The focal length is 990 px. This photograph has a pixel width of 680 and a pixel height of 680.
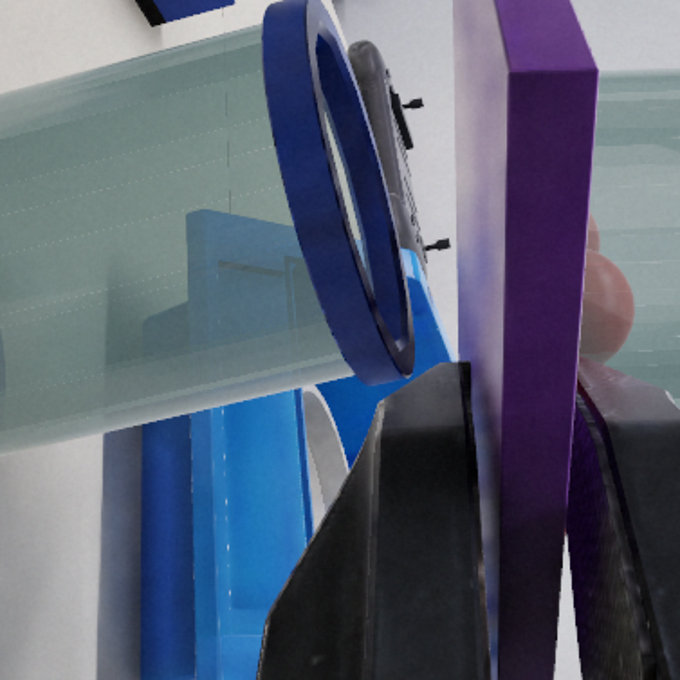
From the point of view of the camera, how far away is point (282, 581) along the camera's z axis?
21.6 centimetres

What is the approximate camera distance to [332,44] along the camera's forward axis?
5.86 inches

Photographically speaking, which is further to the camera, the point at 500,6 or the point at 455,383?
the point at 455,383

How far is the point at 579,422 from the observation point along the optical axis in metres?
0.084

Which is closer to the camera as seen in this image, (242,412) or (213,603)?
(213,603)

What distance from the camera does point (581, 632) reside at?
0.286 ft

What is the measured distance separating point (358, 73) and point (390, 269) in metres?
0.690

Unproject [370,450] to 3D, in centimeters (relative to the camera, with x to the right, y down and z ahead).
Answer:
(0.3, 0.9, 8.5)

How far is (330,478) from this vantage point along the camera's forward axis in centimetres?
30.2

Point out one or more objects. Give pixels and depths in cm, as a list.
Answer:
- jar (62, 219): 12.5 cm

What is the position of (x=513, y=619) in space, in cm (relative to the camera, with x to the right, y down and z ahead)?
(1.4, 2.3, 7.9)

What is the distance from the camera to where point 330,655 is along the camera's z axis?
68 millimetres

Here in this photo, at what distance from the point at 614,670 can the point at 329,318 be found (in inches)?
2.52

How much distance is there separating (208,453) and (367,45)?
26.17 inches

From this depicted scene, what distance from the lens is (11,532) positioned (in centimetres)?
19.6

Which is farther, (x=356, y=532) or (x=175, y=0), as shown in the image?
(x=175, y=0)

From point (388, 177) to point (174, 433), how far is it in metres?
0.534

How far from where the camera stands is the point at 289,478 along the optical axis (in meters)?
0.230
